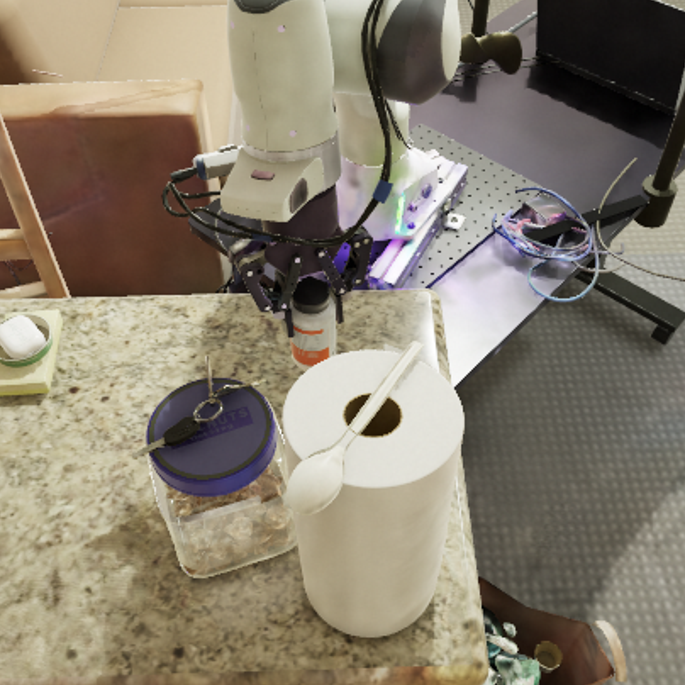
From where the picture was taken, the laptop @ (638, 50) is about 1.64 m away.
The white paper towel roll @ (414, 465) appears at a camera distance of 0.59 m.
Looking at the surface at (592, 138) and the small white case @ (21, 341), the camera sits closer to the small white case @ (21, 341).
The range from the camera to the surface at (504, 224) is 1.44 m.
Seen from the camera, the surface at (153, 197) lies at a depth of 1.99 m.
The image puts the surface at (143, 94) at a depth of 1.87 m.
